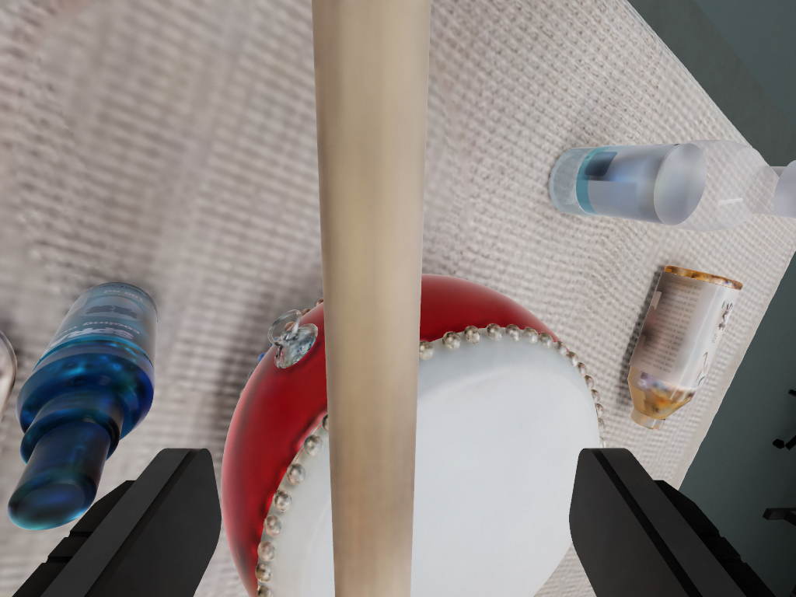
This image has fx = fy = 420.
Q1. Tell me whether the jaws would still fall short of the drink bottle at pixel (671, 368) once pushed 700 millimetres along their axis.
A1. no

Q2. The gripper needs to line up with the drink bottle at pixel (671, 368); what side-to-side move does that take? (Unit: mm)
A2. 276 to the right

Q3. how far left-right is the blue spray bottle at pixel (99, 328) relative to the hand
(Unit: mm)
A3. 119 to the left

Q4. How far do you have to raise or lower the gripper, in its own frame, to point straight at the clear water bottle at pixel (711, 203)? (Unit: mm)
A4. 33 up

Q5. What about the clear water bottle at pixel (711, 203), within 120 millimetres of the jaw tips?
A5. no

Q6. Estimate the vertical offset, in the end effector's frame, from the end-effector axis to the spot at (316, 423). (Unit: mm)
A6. 53 down

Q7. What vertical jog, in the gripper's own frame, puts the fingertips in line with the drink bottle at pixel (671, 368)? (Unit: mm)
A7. 144 down

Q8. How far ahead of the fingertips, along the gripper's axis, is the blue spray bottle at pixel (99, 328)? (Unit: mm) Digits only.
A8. 94

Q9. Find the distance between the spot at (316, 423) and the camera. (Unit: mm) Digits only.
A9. 187

